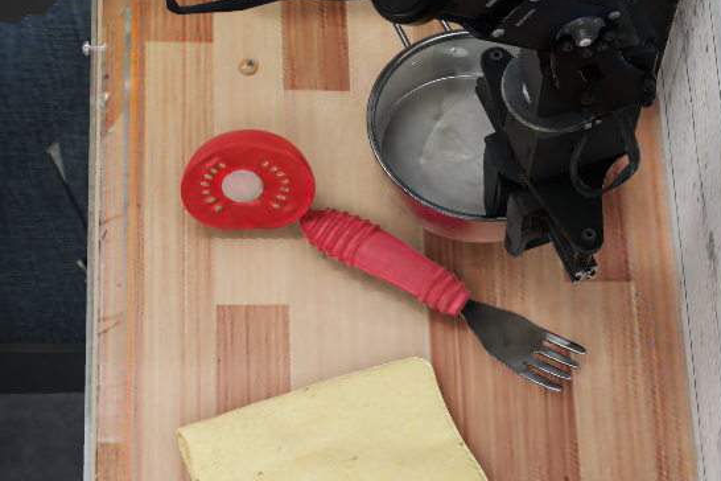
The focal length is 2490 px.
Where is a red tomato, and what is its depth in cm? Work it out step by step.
Position in the image: (231, 186)
Opposite edges: (181, 179), (313, 179)
Span in pixels = 313 - 181 = 132 px
True span ≈ 5.7 cm
Distance from the camera = focal length × true span / span in pixels = 2490 × 5.7 / 132 = 107.5 cm
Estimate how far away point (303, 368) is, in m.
1.058
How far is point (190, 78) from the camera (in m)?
1.128
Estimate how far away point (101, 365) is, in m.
1.049
